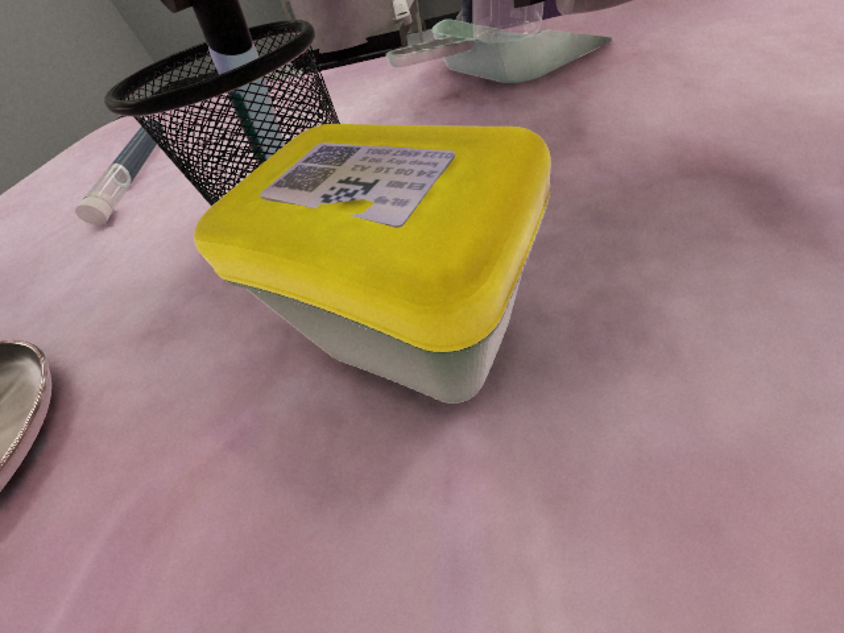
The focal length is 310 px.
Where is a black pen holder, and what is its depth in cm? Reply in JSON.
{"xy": [248, 69], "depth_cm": 10.7}
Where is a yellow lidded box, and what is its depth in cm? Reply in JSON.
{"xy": [381, 354], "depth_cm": 9.3}
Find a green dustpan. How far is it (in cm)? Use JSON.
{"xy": [541, 56], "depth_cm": 27.0}
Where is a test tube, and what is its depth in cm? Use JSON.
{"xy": [107, 193], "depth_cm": 28.1}
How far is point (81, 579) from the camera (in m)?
0.110
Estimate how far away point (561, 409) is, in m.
0.113
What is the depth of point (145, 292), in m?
0.205
